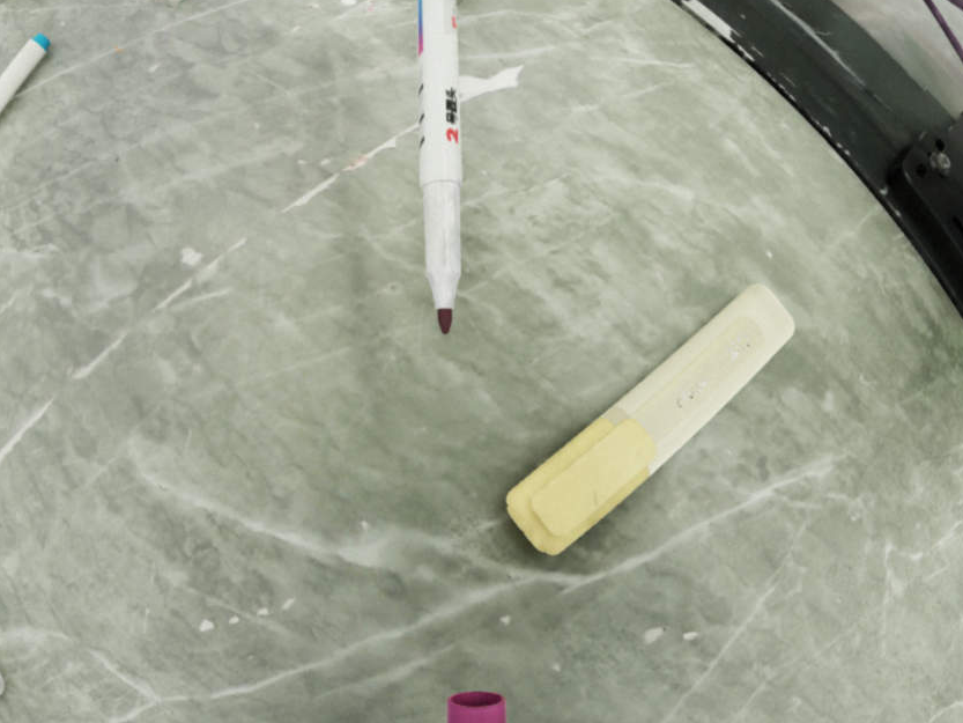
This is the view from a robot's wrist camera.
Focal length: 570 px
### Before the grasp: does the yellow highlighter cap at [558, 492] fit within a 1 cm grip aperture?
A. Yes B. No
B. No

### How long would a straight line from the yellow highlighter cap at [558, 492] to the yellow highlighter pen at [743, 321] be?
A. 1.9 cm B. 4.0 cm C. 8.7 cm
C. 8.7 cm

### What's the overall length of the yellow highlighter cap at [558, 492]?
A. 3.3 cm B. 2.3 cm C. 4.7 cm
C. 4.7 cm

